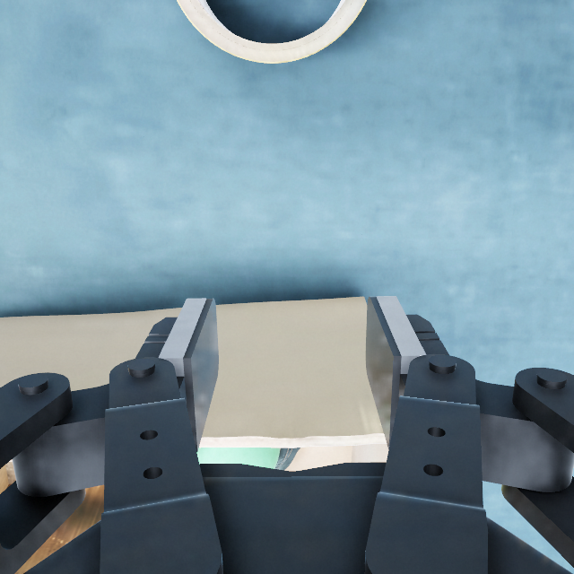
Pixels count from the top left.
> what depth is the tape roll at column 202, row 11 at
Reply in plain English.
Estimated at 27.0 centimeters.
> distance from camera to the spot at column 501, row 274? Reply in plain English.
About 36.7 centimeters.
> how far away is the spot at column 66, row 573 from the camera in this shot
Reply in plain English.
Close to 7.2 centimeters.
